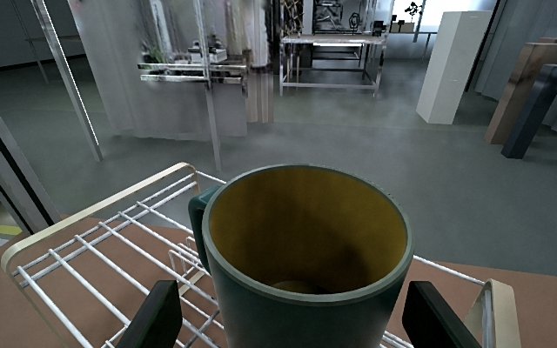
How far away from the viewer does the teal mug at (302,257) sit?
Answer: The distance from the camera to the teal mug at (302,257) comes out to 0.166 metres.
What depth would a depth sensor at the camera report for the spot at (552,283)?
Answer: From the lens, the spot at (552,283) is about 0.365 metres away.
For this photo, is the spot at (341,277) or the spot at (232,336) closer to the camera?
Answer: The spot at (341,277) and the spot at (232,336) differ in depth, and the closer of them is the spot at (232,336).
